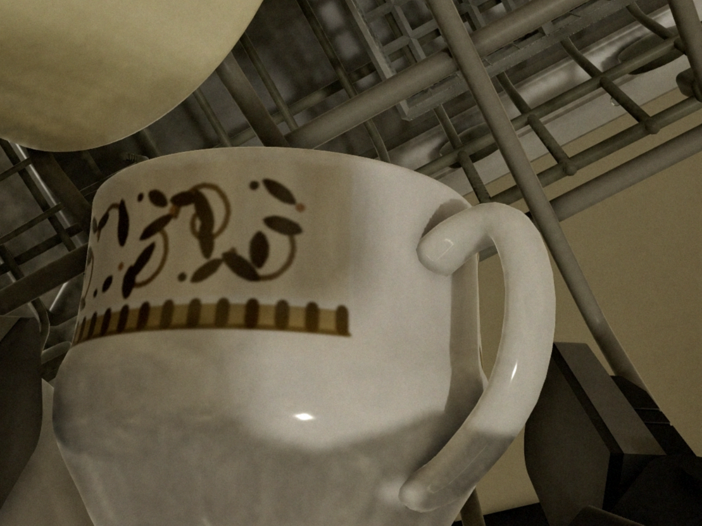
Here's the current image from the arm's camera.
**Question:** Give the horizontal offset in the image from the fingertips to the spot at x=401, y=64.
**Answer:** 0.053 m to the right

**Question:** From the fingertips, how far forward (along the gripper axis) is the spot at x=401, y=64?
**Answer:** 0.389 m

